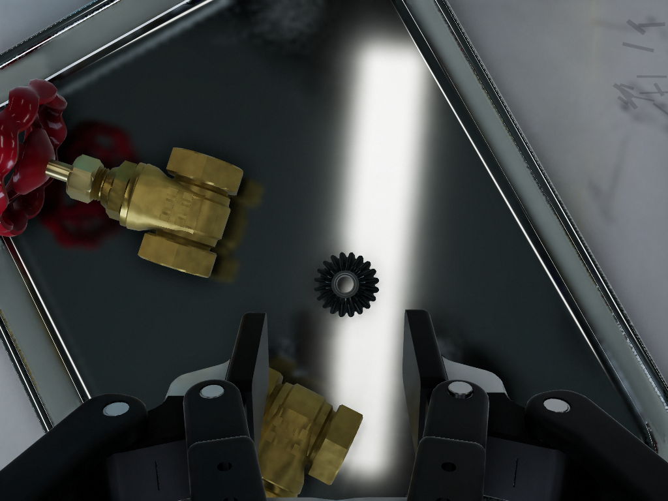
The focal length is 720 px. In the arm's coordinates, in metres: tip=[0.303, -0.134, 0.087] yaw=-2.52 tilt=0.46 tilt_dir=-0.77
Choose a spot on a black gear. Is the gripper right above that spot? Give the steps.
Black gear: pixel (350, 300)
Going straight down, the gripper lands at: (346, 334)
Error right in the image: about 0.002 m
Error up in the image: about 0.011 m
Image right, in the arm's axes = (cos(yaw), sin(yaw)) = (cos(-2.52), sin(-2.52)) = (-0.813, -0.582)
Image up, in the arm's axes = (-sin(yaw), cos(yaw)) = (0.582, -0.813)
Move = error right * image right + error up * image up = 0.002 * (-0.813, -0.582) + 0.011 * (0.582, -0.813) = (0.005, -0.010) m
Target = tip + move = (0.303, -0.134) + (0.005, -0.010) = (0.308, -0.144) m
Length of the move = sqrt(0.005^2 + (-0.010)^2) = 0.011 m
Lined up (within 0.02 m)? 0.011 < 0.02, so yes
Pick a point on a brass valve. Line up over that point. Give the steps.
Brass valve: pixel (137, 197)
Going straight down, the gripper lands at: (346, 334)
Error right in the image: about -0.062 m
Error up in the image: about 0.042 m
Image right, in the arm's axes = (cos(yaw), sin(yaw)) = (cos(-2.52), sin(-2.52)) = (-0.813, -0.582)
Image up, in the arm's axes = (-sin(yaw), cos(yaw)) = (0.582, -0.813)
Move = error right * image right + error up * image up = -0.062 * (-0.813, -0.582) + 0.042 * (0.582, -0.813) = (0.075, 0.002) m
Target = tip + move = (0.303, -0.134) + (0.075, 0.002) = (0.378, -0.132) m
Length of the move = sqrt(0.075^2 + 0.002^2) = 0.075 m
Already lined up (within 0.02 m)? 0.075 >= 0.02, so no
